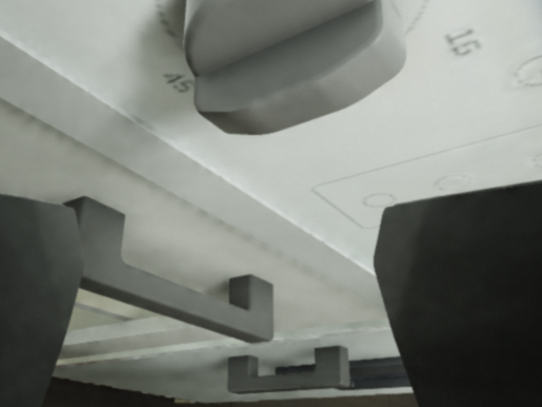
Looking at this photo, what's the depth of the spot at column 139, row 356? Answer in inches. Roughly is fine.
18 inches.
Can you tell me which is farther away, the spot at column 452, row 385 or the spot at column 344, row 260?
The spot at column 344, row 260.
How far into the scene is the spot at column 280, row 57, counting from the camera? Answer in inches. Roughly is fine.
4 inches.
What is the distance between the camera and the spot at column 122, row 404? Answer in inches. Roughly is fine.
27 inches.
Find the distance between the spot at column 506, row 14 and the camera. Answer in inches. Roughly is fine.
5 inches.
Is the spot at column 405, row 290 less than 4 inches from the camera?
Yes.
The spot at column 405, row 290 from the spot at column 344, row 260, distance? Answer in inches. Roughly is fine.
7 inches.
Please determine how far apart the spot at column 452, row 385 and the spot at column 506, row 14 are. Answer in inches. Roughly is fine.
3 inches.
